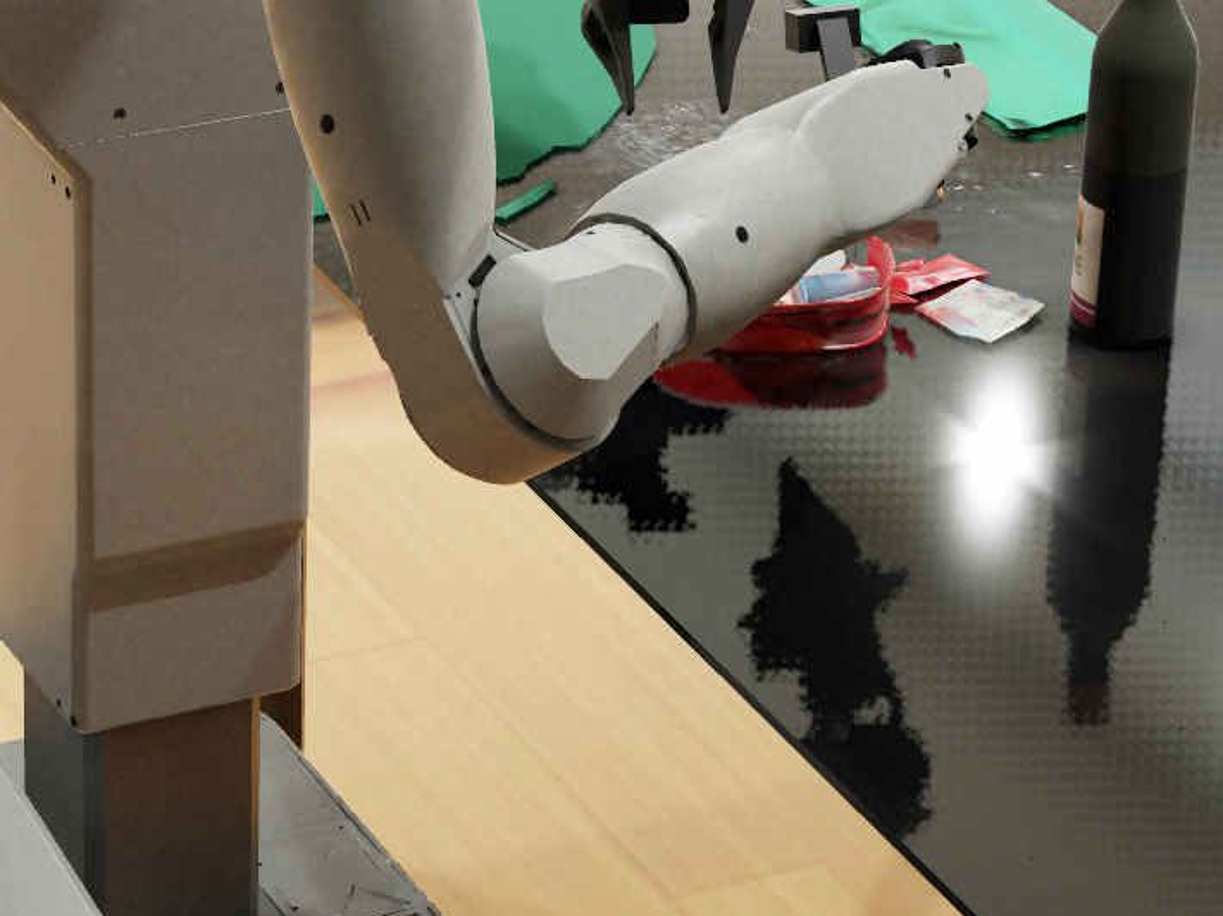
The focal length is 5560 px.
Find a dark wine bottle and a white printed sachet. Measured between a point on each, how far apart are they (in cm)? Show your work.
Dark wine bottle: at (1134, 54), depth ≈ 350.6 cm
White printed sachet: at (972, 307), depth ≈ 363.1 cm
Offset in the image plane ≈ 18.4 cm
Depth offset = 363.1 − 350.6 = 12.5 cm
Total distance = √(offset in the image plane² + depth offset²) = √(18.4² + 12.5²) = 22.2 cm
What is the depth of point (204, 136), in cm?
333.8
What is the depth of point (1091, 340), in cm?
361.4
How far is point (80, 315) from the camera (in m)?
3.357
